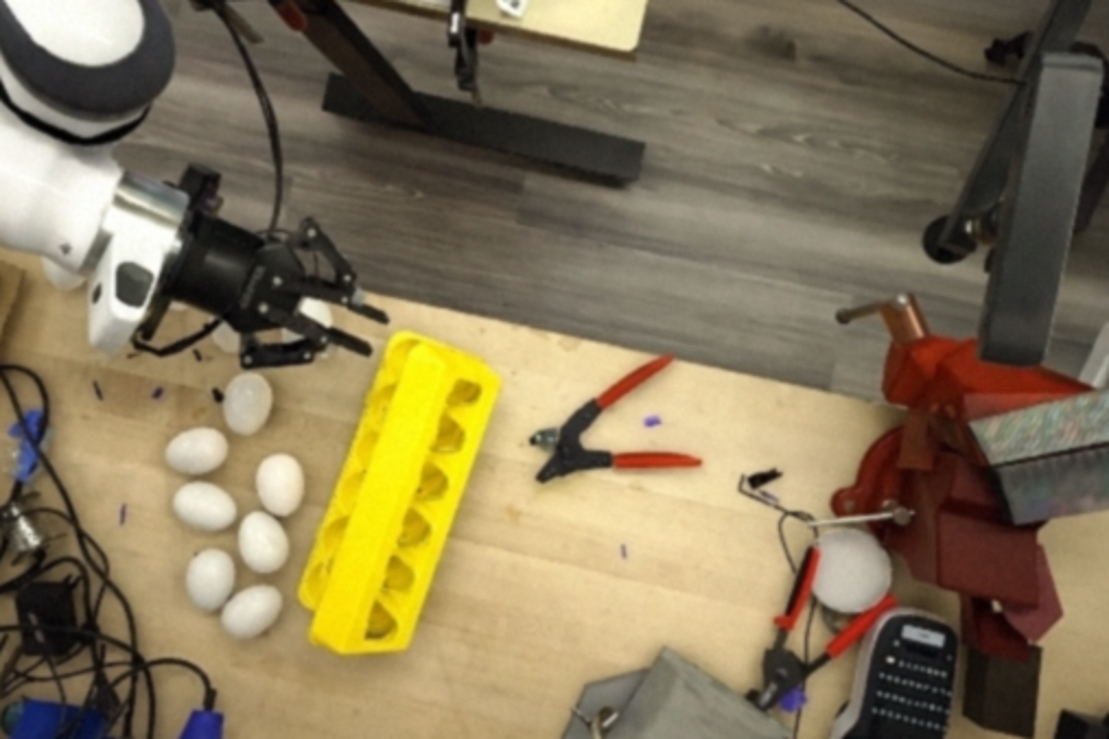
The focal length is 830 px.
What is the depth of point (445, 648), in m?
0.858
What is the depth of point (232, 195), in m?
1.826
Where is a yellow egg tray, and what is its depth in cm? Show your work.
Location: (403, 549)
Edge pixels: (339, 653), (448, 345)
Size in the image = √((448 − 339)² + (653 − 345)²) = 327 px
Actual size ≈ 28.9 cm
Depth = focal length × actual size / size in the image = 830 × 28.9 / 327 = 73.4 cm
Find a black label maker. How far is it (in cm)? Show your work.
Location: (900, 665)
Edge pixels: (851, 700), (951, 710)
Size in the image = √((951 − 851)² + (710 − 700)²) = 100 px
Actual size ≈ 9.0 cm
Depth = focal length × actual size / size in the image = 830 × 9.0 / 100 = 74.7 cm
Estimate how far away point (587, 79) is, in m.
1.777
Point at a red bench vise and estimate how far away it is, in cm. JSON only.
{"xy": [950, 473], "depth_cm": 69.4}
